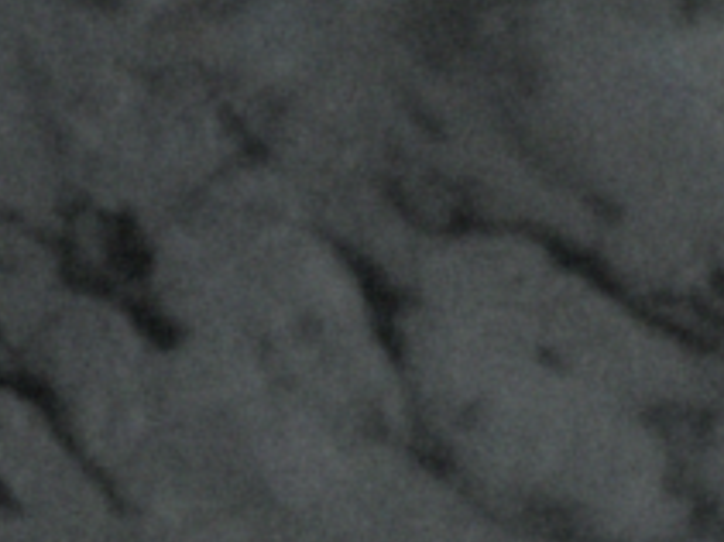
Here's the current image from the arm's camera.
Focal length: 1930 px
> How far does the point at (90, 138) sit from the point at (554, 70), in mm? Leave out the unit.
80
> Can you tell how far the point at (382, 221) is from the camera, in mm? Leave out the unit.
337
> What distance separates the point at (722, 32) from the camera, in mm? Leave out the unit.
330
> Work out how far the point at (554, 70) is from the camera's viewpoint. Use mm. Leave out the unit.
331
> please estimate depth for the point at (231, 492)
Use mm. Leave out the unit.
350
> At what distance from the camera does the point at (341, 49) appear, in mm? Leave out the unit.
329
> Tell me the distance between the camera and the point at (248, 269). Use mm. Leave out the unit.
339
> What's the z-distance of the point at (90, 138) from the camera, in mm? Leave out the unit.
332
